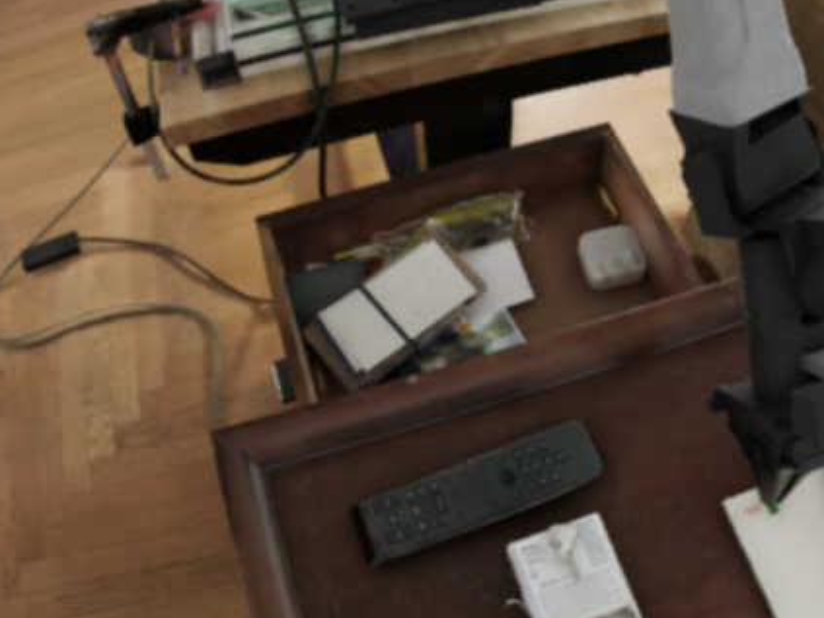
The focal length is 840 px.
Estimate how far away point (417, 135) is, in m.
0.929
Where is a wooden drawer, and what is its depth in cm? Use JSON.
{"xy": [569, 156], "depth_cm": 85.9}
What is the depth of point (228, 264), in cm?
148.9
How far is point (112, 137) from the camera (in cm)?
166.4
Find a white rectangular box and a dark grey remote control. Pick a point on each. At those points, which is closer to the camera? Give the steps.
White rectangular box: at (583, 613), depth ~ 51.0 cm
Dark grey remote control: at (552, 453), depth ~ 58.9 cm
Compare the depths: 51.0 < 58.9
Answer: white rectangular box
